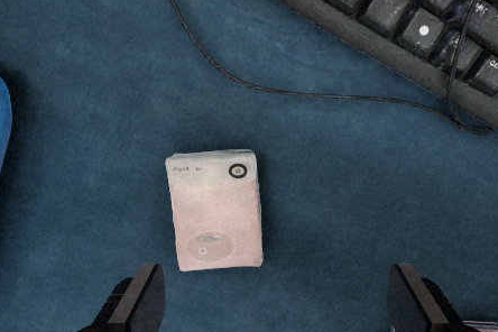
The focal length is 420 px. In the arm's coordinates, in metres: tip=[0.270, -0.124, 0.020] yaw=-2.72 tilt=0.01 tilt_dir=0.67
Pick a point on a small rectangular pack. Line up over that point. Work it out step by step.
Small rectangular pack: pixel (211, 203)
Going straight down, the gripper lands at: (275, 183)
Error right in the image ≈ -0.038 m
Error up in the image ≈ -0.005 m
Image right, in the arm's axes = (cos(yaw), sin(yaw)) = (cos(-2.72), sin(-2.72)) = (-0.912, -0.409)
Image up, in the arm's axes = (-sin(yaw), cos(yaw)) = (0.409, -0.912)
Move = error right × image right + error up × image up = -0.038 × (-0.912, -0.409) + (-0.005) × (0.409, -0.912) = (0.033, 0.020) m
Goal = tip + move = (0.270, -0.124) + (0.033, 0.020) = (0.303, -0.104) m
Distance to move = √(0.033² + 0.020²) = 0.039 m
Lined up before the move (within 0.02 m)? 0.039 ≥ 0.02, so no
